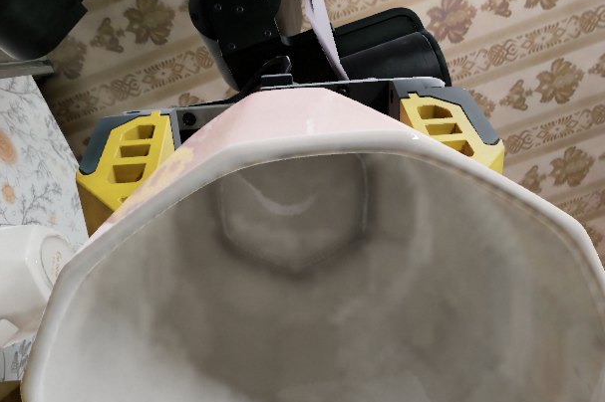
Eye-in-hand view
- sideways move to the spot at 117,145: left by 0.051 meters
- distance, fingertips to the spot at 345,74: 0.199 meters
- side offset from the gripper to the spot at 354,206: right by 0.027 meters
- tool tip to the spot at 117,145 along axis: 0.083 meters
